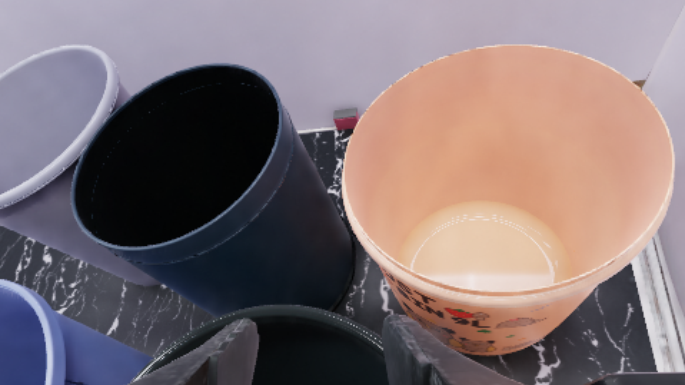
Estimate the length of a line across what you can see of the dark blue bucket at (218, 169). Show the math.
Actual size: about 19.6 cm
Edges: (125, 260), (311, 160)
Size in the image = sqrt((311 - 125)^2 + (260 - 160)^2) = 211 px
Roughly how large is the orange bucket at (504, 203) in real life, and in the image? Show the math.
Actual size: about 24.5 cm
Edges: (387, 281), (623, 75)
Size in the image = sqrt((623 - 387)^2 + (281 - 75)^2) = 313 px
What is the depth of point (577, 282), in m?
0.259
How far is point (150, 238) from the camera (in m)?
0.497
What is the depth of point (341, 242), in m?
0.518
